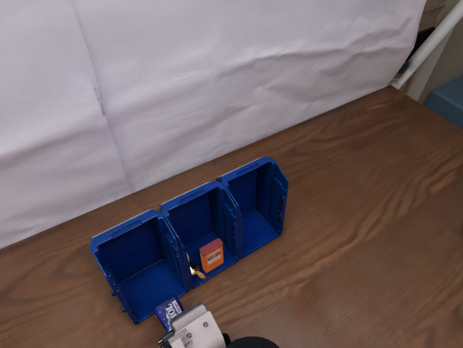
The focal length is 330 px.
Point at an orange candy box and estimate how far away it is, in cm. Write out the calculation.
Position in the image: (209, 252)
Opposite edges: (201, 262), (222, 249)
Size in pixels = √((222 - 201)² + (262 - 249)²) = 25 px
Real size ≈ 4.3 cm
Distance from the camera = focal length × real size / size in pixels = 330 × 4.3 / 25 = 56.8 cm
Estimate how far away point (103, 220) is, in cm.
64.2
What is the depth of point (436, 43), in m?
1.103
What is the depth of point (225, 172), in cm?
74.7
